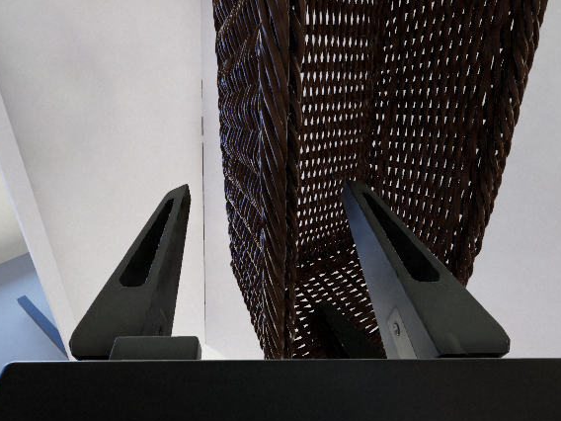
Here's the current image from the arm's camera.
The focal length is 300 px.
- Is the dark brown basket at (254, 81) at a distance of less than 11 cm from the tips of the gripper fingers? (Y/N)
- Y.
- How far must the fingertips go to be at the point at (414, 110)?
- 18.4 cm.
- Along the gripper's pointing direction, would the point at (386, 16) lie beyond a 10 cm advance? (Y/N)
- Y.
